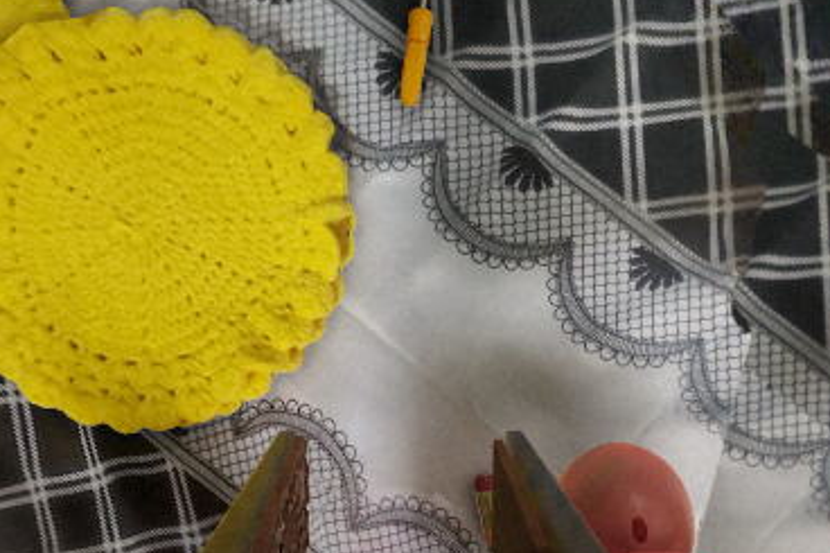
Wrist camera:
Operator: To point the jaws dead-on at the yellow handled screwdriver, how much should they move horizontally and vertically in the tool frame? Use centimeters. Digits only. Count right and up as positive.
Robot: +1.4, +16.3
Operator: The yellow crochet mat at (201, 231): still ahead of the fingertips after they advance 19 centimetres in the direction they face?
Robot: Yep
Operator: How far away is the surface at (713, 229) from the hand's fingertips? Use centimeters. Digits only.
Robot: 35.6
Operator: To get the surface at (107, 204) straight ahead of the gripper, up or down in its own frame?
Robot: up
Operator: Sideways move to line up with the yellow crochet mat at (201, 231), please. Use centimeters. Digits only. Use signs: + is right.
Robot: -12.9
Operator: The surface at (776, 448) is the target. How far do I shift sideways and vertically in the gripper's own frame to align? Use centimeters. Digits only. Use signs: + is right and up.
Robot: +23.8, -9.5
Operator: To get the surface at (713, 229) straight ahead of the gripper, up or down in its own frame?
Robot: up
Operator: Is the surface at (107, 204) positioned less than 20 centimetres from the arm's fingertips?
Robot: Nope
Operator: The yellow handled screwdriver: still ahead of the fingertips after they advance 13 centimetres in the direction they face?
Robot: Yep
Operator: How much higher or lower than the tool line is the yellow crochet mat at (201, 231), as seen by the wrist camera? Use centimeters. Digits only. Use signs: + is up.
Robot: +3.8
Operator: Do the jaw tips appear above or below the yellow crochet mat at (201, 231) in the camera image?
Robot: Below
